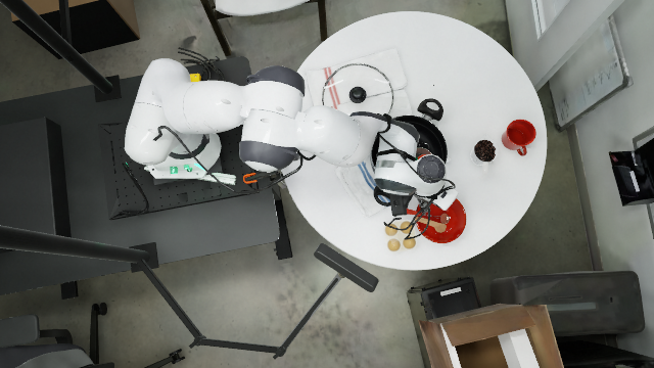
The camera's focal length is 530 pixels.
Between the point at (607, 199) and the red mug located at (522, 128), the one closer to the camera is the red mug located at (522, 128).
The depth of the white towel located at (386, 62) is 1.84 m.
The camera is separated from the point at (403, 23) by 1.88 m.
As the crow flies, the red mug located at (522, 128) to the white towel located at (386, 62) is 0.51 m.
The 3D distance between the point at (294, 33) and the point at (456, 47) comes to 1.03 m.
Ranking the point at (456, 47) and the point at (294, 33) by depth, the farther comes out as the point at (294, 33).
By my estimate, the point at (613, 330) is 1.97 m from the camera.
